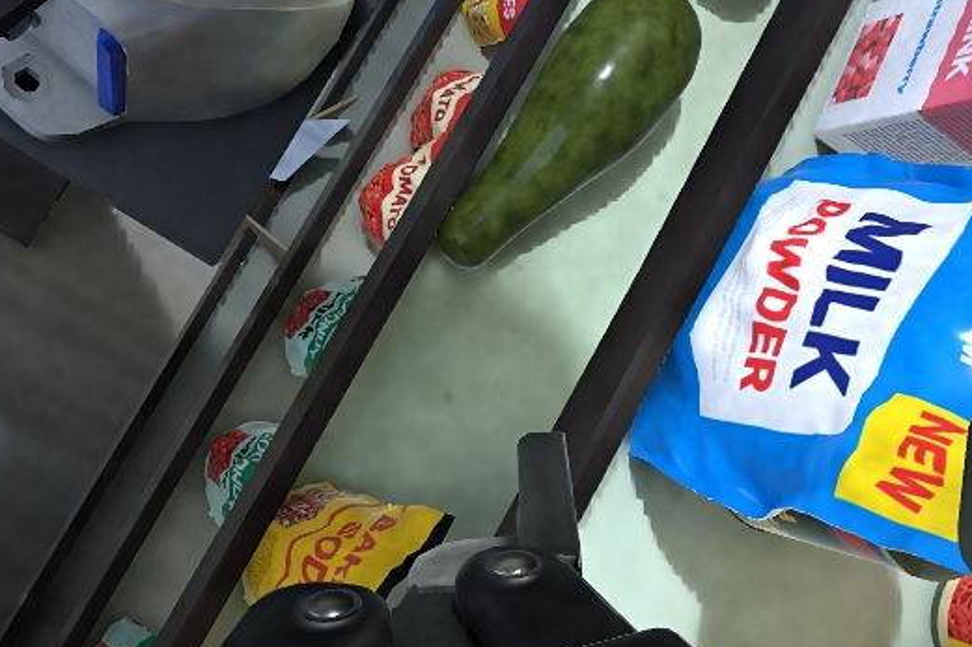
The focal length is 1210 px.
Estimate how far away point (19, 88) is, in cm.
41.9
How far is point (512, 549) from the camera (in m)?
0.124
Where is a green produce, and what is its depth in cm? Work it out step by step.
Position in the image: (620, 94)
Edge pixels: (526, 96), (614, 165)
Span in the image = sqrt((614 - 526)^2 + (165 - 96)^2) = 112 px
Physical span ≈ 6.0 cm
Distance = focal length * physical span / span in the image = 1210 * 6.0 / 112 = 64.8 cm
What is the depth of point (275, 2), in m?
0.138
